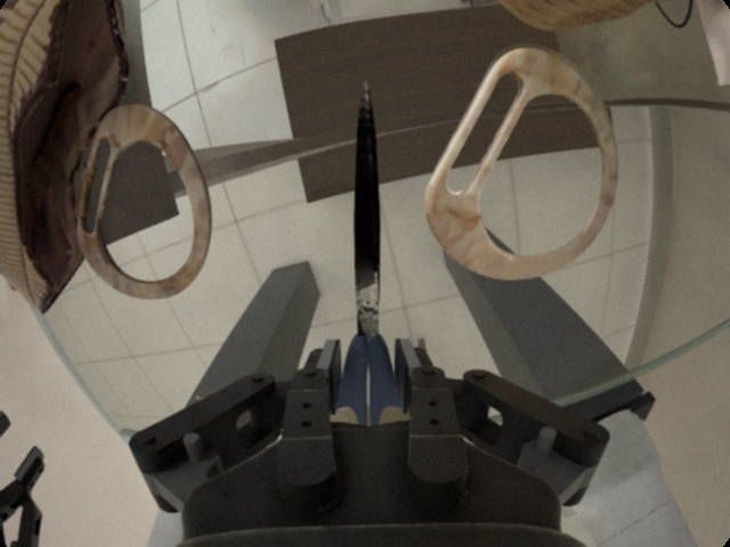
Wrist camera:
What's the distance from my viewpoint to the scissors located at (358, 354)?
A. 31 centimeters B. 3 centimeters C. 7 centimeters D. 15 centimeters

D

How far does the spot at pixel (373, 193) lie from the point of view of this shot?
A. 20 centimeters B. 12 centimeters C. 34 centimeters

B

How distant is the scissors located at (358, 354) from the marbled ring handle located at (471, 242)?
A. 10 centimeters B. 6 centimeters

A

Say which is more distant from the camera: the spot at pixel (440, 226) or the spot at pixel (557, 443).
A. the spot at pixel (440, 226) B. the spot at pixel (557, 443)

A

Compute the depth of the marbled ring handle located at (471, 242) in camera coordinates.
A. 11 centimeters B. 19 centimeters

B

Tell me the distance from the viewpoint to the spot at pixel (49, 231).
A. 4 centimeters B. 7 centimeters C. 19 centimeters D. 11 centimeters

C

